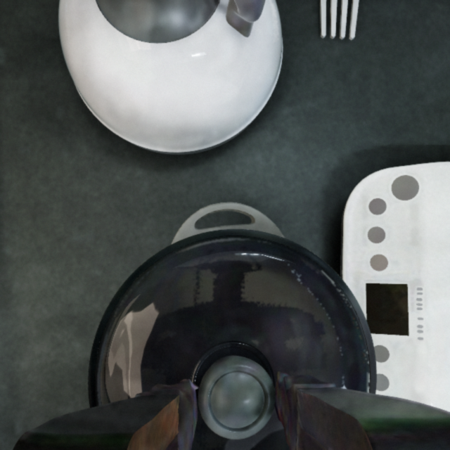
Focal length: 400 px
Estimate how far the white fork @ (353, 28) sits to the left or right of the gripper tips. Measure in cm. Use signs: + is right. Answer: 7.4
does the white kettle @ (138, 106) fall within 8 cm of gripper tips Answer: Nope.
How far away does the white fork @ (353, 28) sit from the point where this was shot (cm)? Answer: 24.2
